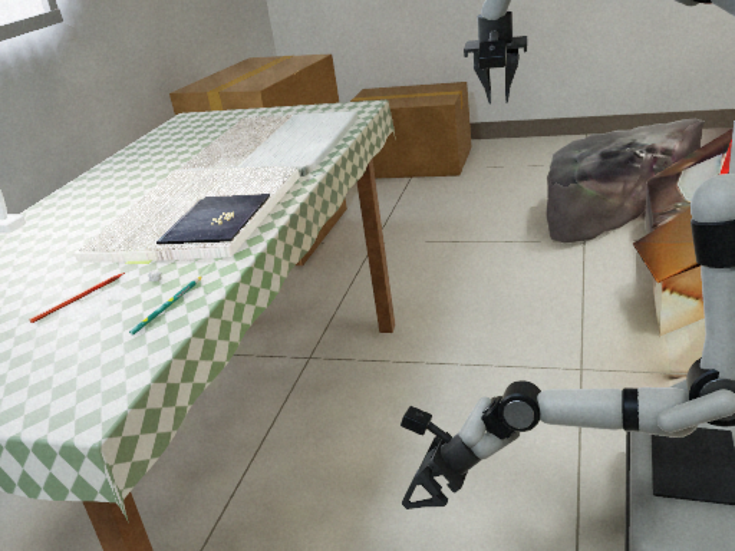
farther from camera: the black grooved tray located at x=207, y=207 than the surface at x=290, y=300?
no
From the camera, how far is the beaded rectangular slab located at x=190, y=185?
1.5 meters
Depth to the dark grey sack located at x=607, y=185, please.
2.6 meters
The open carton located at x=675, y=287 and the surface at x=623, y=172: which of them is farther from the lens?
the surface at x=623, y=172
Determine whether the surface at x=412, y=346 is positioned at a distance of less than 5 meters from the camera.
yes
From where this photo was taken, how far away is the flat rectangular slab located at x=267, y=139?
1.8 meters
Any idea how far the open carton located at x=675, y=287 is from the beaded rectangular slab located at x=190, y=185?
1.4 meters
